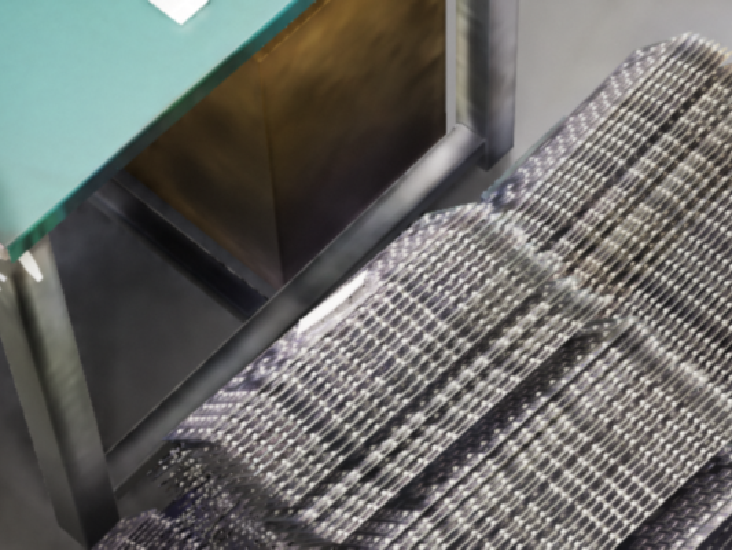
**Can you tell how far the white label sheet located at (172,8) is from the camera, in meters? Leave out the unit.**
2.34

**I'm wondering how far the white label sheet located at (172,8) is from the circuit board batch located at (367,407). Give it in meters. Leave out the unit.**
0.42

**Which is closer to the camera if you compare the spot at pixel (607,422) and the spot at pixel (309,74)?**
spot at pixel (607,422)

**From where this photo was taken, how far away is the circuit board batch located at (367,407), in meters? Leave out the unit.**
2.37

